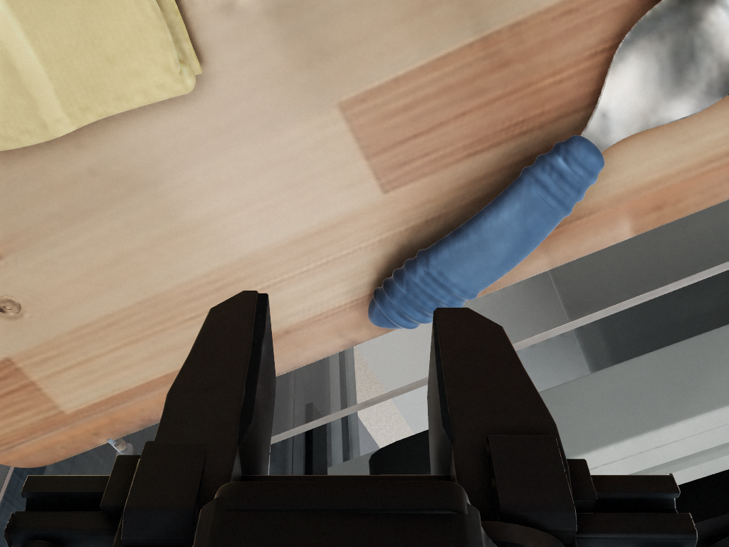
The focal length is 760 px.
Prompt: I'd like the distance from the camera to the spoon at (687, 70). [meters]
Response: Estimated at 0.193 meters.

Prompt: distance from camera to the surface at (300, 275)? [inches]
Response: 9.0 inches or so.

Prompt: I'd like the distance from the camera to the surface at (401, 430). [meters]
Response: Somewhere near 1.037 meters.

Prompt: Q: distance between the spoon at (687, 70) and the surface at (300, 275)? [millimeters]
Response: Somewhere around 119 millimeters.

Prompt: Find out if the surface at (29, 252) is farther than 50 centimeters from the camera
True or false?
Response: false

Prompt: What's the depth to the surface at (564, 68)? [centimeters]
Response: Maybe 19.5 centimeters.

